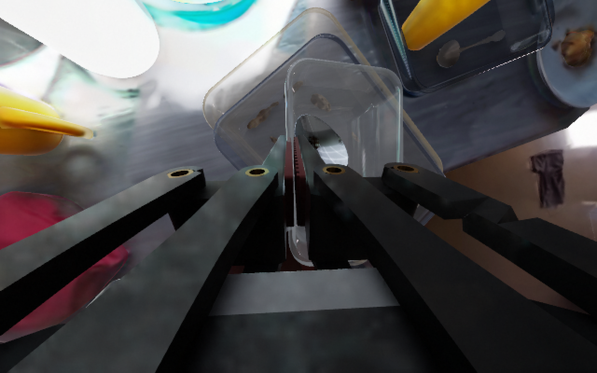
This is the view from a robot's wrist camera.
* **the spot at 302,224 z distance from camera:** 6.6 centimeters
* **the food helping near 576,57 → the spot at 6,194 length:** 95.5 centimeters
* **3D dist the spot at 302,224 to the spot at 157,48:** 32.0 centimeters
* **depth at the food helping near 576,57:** 35.0 centimeters
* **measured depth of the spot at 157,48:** 23.1 centimeters
